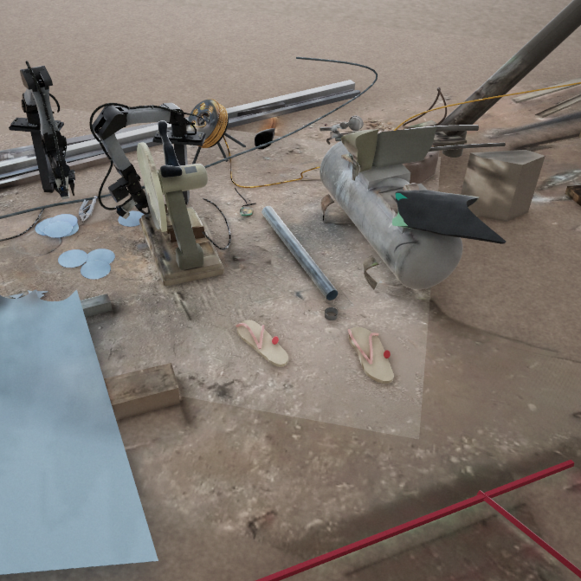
What distance separates the brown wooden block at <143, 388> from the grey air compressor tank at <352, 182>? Report lengths in m. -> 1.21
Kindly provide the distance between the grey steel pipe at <274, 219> and the dark grey pointed slab at <435, 209>. Report lengths in m. -> 0.77
Given the grey steel pipe at <274, 219> and the dark grey pointed slab at <435, 209>, return the one closer to the camera. -> dark grey pointed slab
